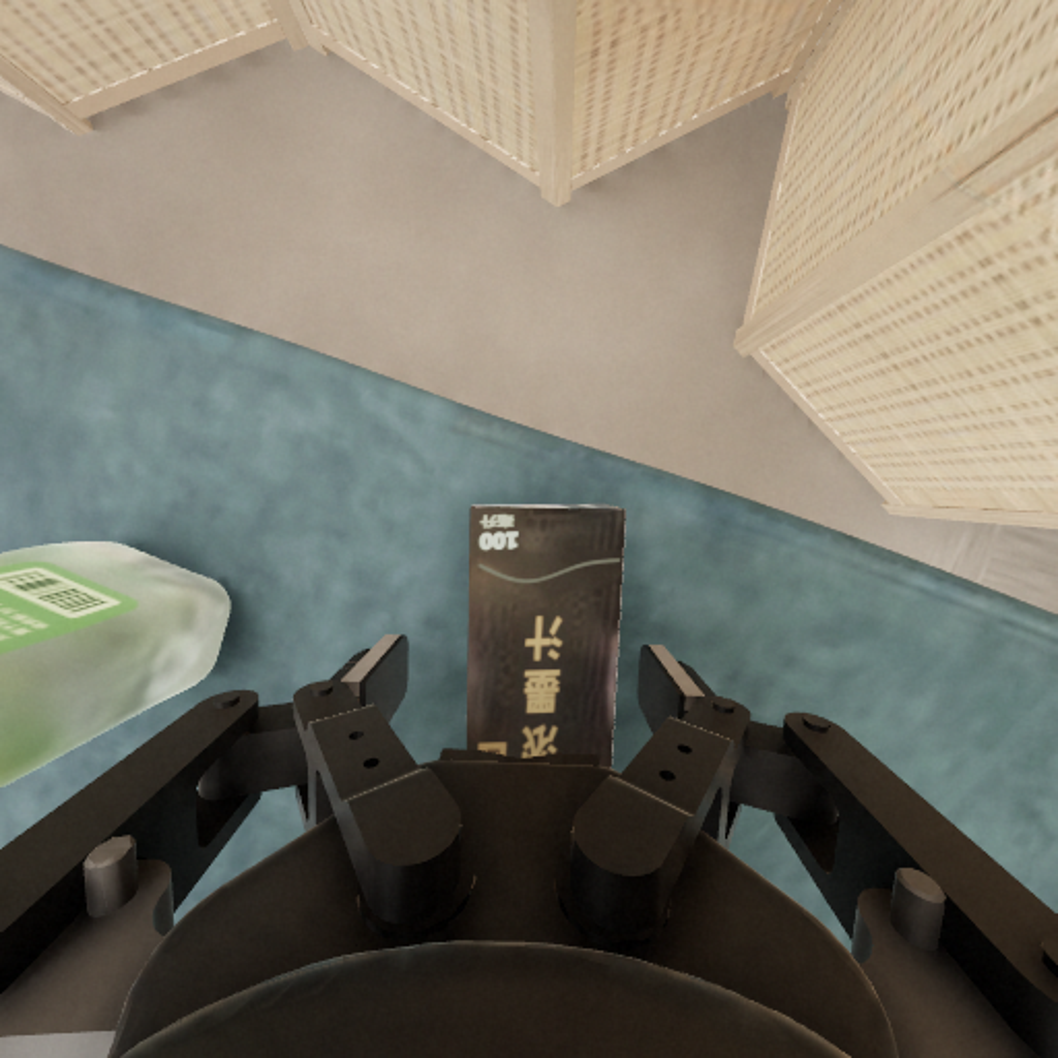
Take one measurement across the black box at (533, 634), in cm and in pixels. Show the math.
Actual size ≈ 4.7 cm
Endpoints: (469, 634), (619, 636)
Apparent size = √((619 - 469)² + (636 - 634)²) = 150 px
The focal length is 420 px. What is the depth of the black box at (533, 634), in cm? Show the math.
Distance from the camera = focal length × actual size / apparent size = 420 × 4.7 / 150 = 13.2 cm
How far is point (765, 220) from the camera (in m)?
0.81
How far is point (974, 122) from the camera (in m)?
0.40
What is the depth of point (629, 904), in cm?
4.8
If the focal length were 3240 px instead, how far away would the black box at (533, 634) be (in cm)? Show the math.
Distance from the camera = focal length × actual size / apparent size = 3240 × 4.7 / 150 = 101.5 cm
